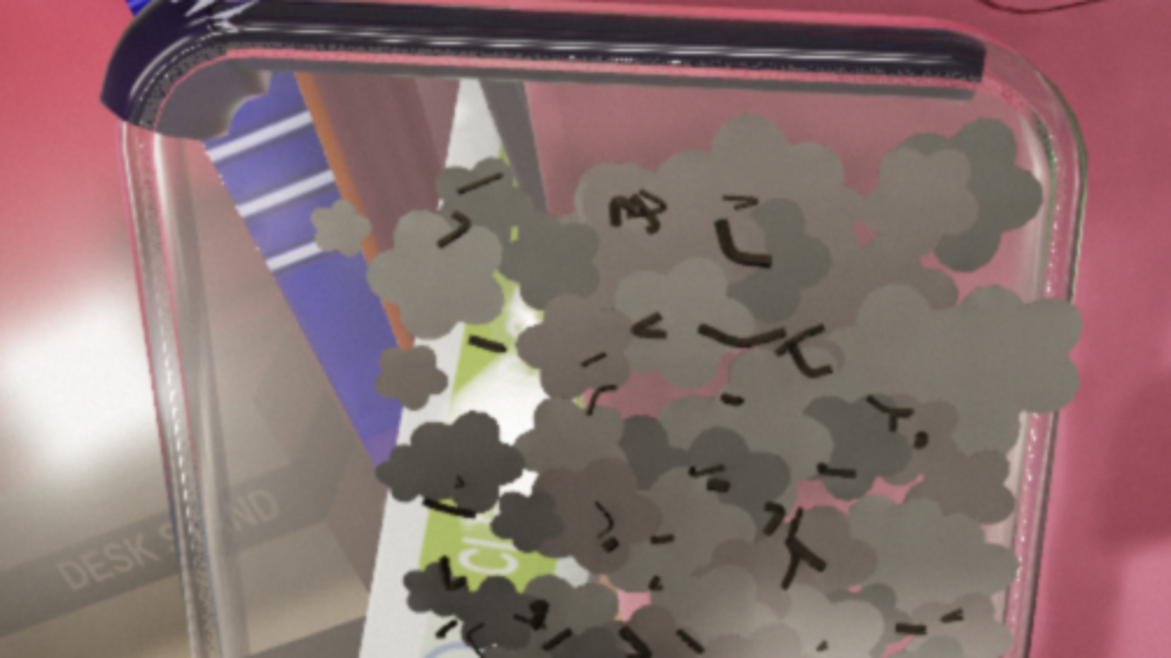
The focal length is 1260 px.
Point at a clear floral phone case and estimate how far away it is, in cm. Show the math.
Position in the image: (477, 316)
Edges: (151, 390), (1077, 390)
Size in the image = 1077 − 151 = 926 px
True size ≈ 6.5 cm
Depth = focal length × true size ÷ size in the image = 1260 × 6.5 ÷ 926 = 8.8 cm
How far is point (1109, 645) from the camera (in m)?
0.132
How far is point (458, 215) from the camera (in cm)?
8.3
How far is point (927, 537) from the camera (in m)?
0.093
